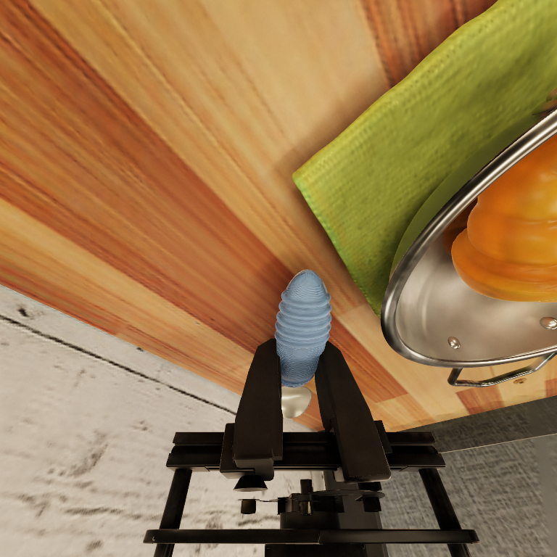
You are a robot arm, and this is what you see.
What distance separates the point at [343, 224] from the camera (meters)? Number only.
0.072
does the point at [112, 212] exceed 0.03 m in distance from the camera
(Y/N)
Y
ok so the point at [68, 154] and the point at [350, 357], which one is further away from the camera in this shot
point at [350, 357]
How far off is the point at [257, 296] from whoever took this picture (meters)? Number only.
0.107
